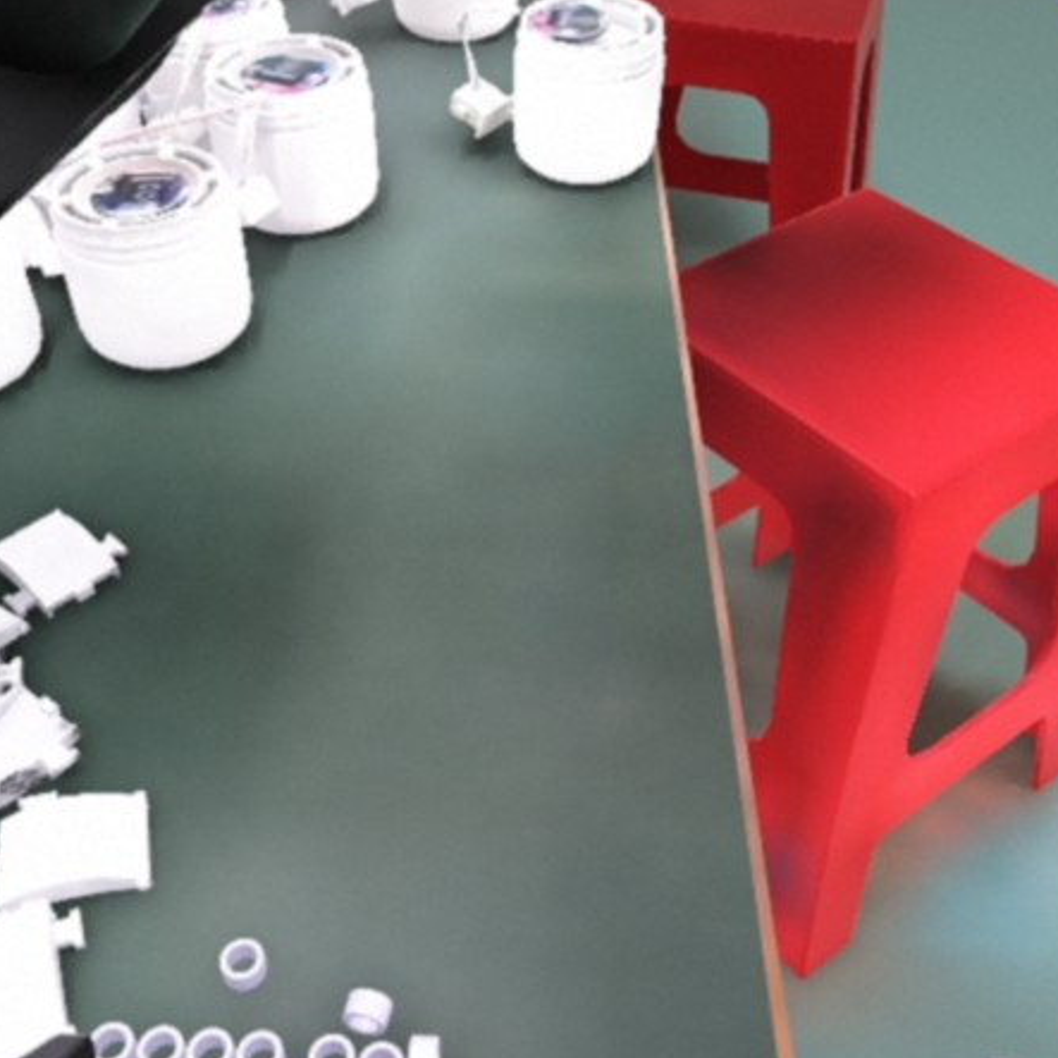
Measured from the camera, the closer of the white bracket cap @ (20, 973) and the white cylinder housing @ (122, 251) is the white bracket cap.
